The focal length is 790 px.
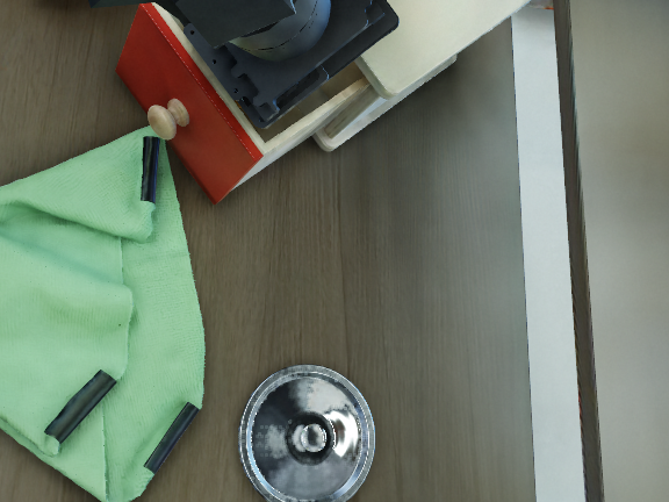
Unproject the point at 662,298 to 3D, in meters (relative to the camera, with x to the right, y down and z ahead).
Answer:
(0.211, 0.030, 0.520)

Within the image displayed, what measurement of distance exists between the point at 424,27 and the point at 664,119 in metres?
0.18

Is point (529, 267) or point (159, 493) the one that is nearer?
point (159, 493)

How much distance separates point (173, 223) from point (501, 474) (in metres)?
0.30

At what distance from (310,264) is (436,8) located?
192 mm

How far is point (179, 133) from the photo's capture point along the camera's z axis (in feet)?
1.69

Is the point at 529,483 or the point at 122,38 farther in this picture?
the point at 529,483

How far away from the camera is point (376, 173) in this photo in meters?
0.60

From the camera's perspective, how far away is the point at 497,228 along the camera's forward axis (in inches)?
25.16

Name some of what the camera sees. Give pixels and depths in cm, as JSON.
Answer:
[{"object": "silver pot lid", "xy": [287, 434], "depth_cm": 52.7}, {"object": "green cloth", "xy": [5, 323], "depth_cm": 45.9}]

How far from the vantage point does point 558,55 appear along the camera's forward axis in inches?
21.59

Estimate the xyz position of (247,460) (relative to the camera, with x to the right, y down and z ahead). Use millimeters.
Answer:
(-56, 136, 512)

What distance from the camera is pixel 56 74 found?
1.711 ft

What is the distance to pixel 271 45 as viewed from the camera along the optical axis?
1.204ft

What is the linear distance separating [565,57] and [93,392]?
0.38 metres

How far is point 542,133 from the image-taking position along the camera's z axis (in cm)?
163.4

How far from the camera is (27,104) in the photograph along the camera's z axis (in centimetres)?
51.0

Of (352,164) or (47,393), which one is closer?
(47,393)
